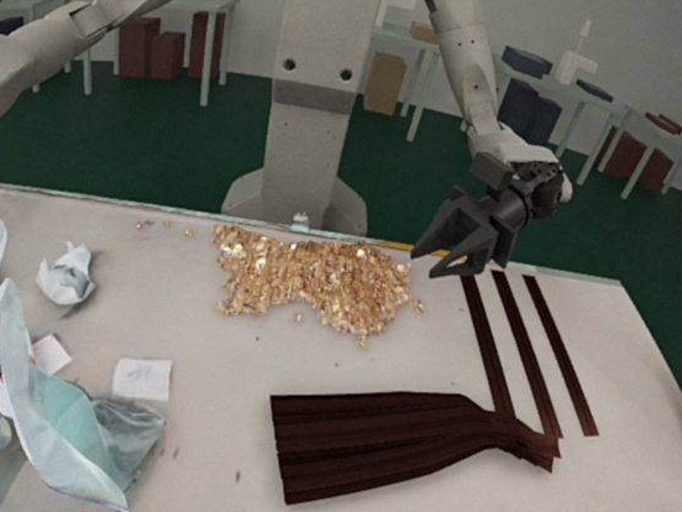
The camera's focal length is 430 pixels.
So how far away from us is the dark brown strip seen at (539, 304) in this picture (centimetres)? Round it. Answer in JSON.
Answer:
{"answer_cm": 67}
Tell me the distance from the viewpoint to pixel (449, 434). In centimetres, please. Round it. Answer in JSON.
Answer:
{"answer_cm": 43}
Check whether the distance from the camera to the crumpled white rag seen at (53, 280) is below 80 cm. Answer in JSON.
Answer:
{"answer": true}
Verify: pixel (225, 298) has smaller depth from the camera than pixel (531, 444). Answer in JSON.
Answer:
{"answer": false}
